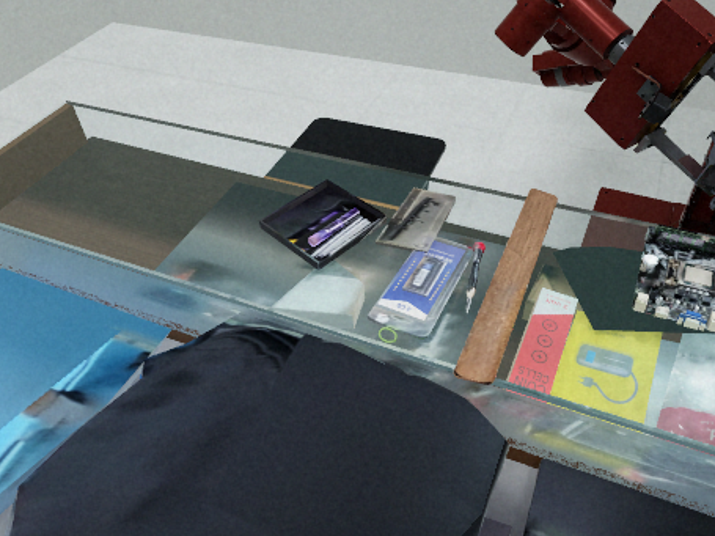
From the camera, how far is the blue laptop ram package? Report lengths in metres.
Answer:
0.845 metres
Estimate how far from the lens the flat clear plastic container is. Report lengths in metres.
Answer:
0.931 metres
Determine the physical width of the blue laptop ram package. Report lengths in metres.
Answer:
0.081 metres
